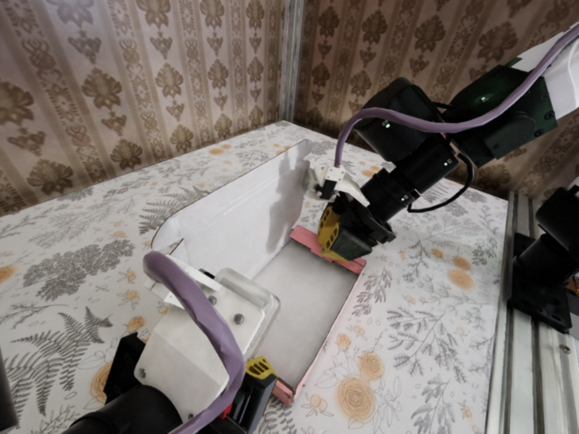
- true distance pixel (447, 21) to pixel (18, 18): 31.6 inches
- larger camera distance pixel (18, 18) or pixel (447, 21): pixel (447, 21)
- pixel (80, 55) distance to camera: 17.0 inches
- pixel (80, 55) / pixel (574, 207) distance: 31.5 inches
